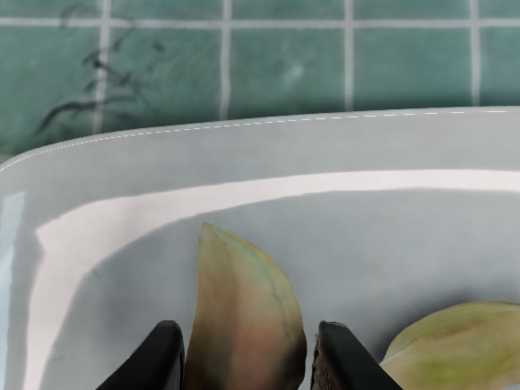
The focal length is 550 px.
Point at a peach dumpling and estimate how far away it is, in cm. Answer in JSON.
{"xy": [246, 355], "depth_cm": 10.5}
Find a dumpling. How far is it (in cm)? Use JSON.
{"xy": [491, 357], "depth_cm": 13.8}
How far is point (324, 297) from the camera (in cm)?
15.7
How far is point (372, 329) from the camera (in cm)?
15.5
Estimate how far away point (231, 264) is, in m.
0.11
